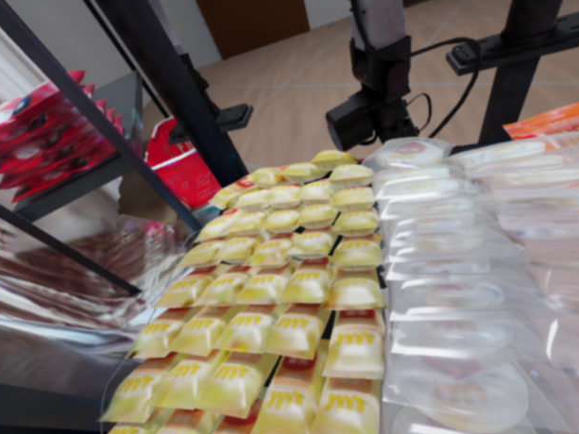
Determine the additional camera distance of point (157, 265) over point (76, 185). -> 351 mm
Determine the additional camera distance of point (364, 60) over point (290, 316). -> 178 mm
Determine the additional camera distance of point (370, 215) over point (357, 324). -> 48 mm
